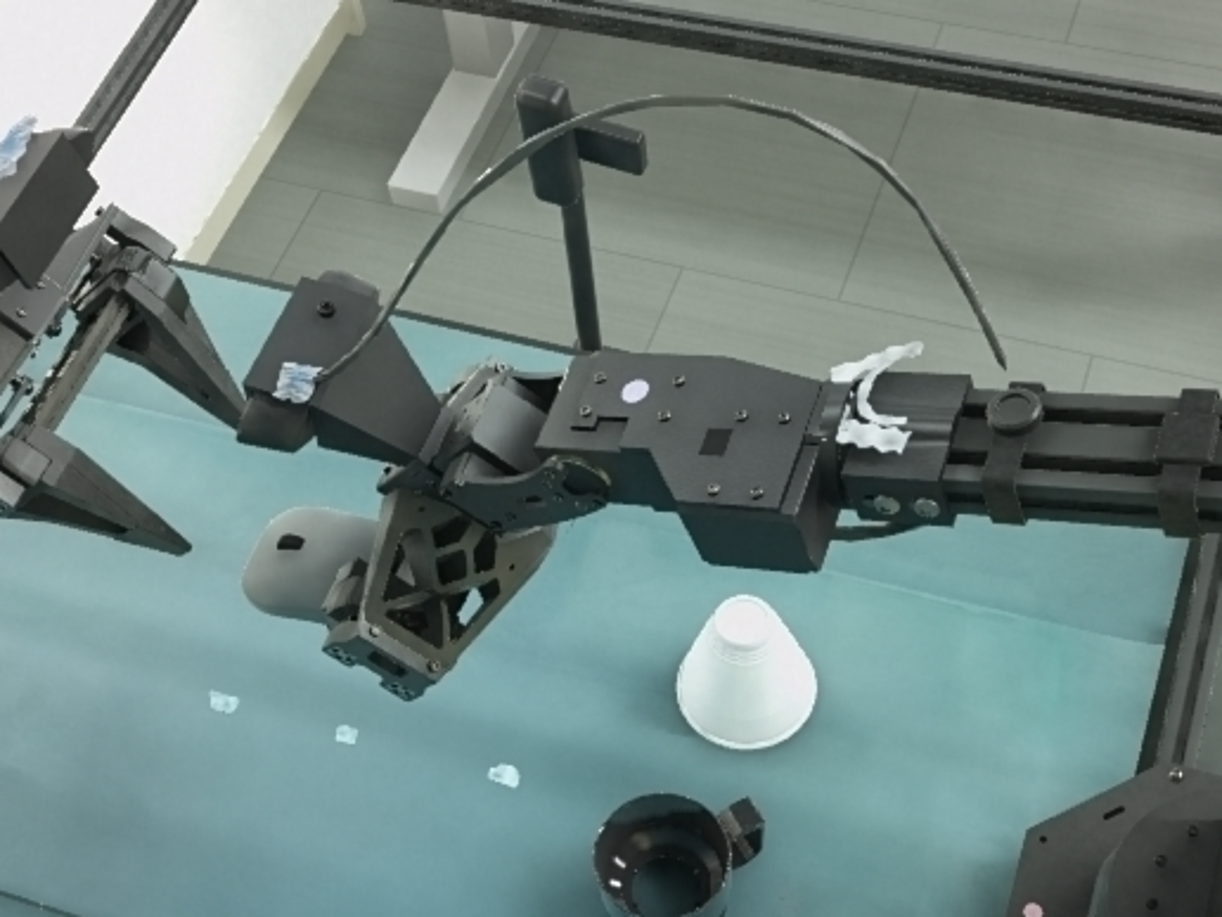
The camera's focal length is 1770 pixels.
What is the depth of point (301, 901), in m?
1.000
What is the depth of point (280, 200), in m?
2.319
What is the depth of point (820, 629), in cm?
105.7
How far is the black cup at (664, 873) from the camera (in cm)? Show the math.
Actual size ≈ 7.6 cm
Opposite edges: (594, 869), (731, 877)
Size in pixels = √((731 - 594)² + (877 - 869)²) = 137 px
Distance = focal length × actual size / size in pixels = 1770 × 7.6 / 137 = 98.2 cm
